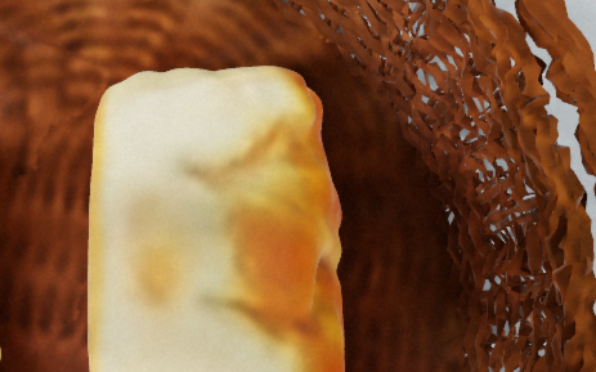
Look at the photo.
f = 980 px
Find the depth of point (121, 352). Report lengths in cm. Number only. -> 18
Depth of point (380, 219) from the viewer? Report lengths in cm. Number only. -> 24
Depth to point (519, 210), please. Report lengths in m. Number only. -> 0.20
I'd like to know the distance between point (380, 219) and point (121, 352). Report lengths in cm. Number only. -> 8
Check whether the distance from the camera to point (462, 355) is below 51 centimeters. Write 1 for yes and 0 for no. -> 1
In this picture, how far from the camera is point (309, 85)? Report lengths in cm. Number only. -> 24
